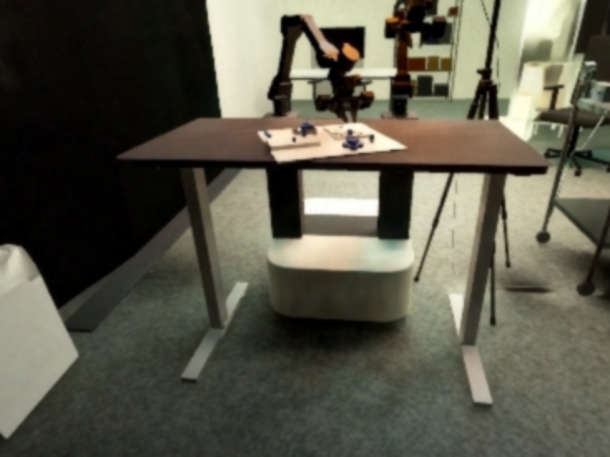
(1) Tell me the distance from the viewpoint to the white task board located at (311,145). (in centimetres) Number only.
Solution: 119
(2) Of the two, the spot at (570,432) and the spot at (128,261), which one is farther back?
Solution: spot at (128,261)
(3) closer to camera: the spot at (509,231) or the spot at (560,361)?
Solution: spot at (560,361)
